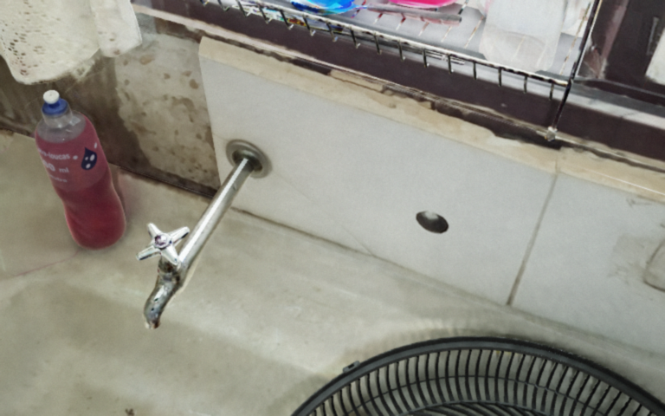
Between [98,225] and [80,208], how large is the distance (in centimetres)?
3.6

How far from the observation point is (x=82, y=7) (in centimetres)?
65.1

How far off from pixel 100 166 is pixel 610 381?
586mm

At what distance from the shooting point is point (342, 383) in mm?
812

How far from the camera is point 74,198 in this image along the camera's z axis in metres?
0.887

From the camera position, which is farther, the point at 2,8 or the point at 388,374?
the point at 388,374

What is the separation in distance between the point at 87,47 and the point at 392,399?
1.529 ft

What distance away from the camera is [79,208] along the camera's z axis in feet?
2.971

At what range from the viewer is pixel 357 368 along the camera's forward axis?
0.818 m

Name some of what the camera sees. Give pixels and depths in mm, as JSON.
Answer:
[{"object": "silver tap handle", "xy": [164, 244], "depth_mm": 689}, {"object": "black round fan guard", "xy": [614, 380], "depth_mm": 818}, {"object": "pink detergent bottle", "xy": [60, 153], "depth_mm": 833}]

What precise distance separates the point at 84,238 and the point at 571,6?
59.9 centimetres

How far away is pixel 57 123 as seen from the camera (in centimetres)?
82.0

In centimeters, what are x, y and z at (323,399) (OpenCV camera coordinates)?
(-0.9, 19.1, 80.1)

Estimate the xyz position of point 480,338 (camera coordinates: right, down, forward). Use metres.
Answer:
(0.156, 0.137, 0.840)

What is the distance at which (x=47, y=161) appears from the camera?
84.7 cm

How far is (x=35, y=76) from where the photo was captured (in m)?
0.666

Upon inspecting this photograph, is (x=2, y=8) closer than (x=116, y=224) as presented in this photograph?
Yes
